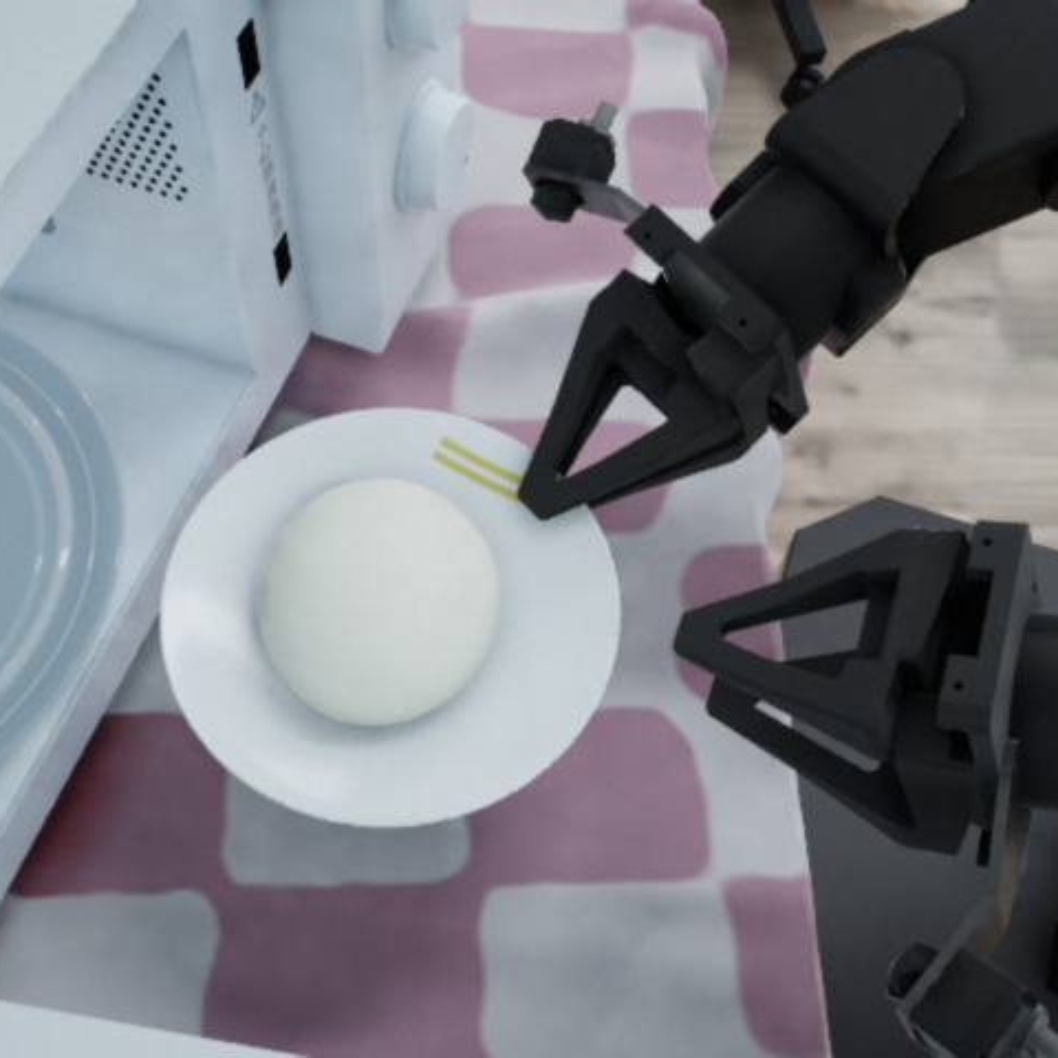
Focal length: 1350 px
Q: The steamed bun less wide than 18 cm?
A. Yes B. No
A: A
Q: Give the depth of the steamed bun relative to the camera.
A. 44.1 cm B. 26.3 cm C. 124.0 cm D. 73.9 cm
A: A
